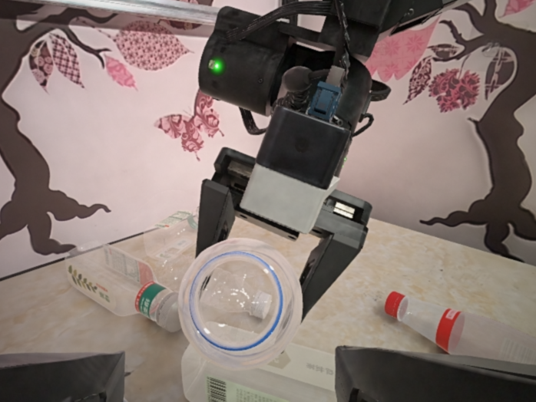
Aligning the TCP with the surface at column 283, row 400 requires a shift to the right.
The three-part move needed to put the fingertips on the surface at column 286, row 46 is 34 millimeters right, 160 millimeters up and 150 millimeters forward.
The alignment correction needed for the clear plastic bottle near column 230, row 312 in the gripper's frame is 7 millimeters left and 33 millimeters down.
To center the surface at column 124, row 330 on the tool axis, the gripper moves 142 millimeters left and 108 millimeters down.
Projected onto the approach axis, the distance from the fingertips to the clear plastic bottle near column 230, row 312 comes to 153 millimeters.
